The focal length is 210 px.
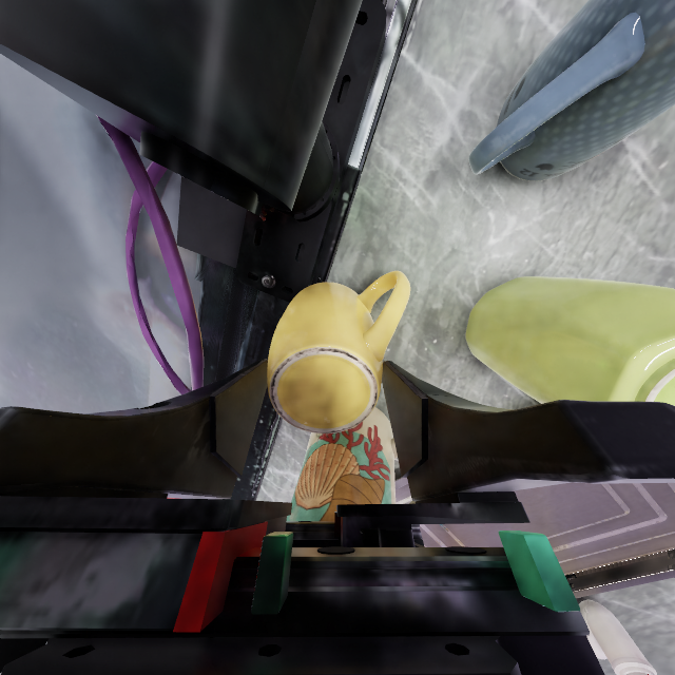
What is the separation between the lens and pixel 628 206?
0.482 ft

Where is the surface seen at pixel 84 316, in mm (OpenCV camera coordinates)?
(-321, -26, 261)

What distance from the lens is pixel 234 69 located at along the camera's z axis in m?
0.047

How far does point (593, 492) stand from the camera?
0.214 m

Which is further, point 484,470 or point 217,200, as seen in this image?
point 217,200

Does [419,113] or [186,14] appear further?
[419,113]

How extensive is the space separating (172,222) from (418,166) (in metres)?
0.230

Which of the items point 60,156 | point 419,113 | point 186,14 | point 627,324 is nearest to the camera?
point 186,14

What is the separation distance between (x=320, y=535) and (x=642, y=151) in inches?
11.87

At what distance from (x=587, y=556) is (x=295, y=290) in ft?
1.480

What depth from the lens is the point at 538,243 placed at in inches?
6.36

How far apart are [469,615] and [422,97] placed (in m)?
0.244

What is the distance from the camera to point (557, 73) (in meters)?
0.101

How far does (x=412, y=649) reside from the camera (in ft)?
0.072

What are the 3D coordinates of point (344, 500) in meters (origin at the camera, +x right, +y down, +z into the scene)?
(0.004, 0.106, 0.133)

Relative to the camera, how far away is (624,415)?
0.035 meters

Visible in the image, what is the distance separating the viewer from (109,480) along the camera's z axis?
4.9 centimetres
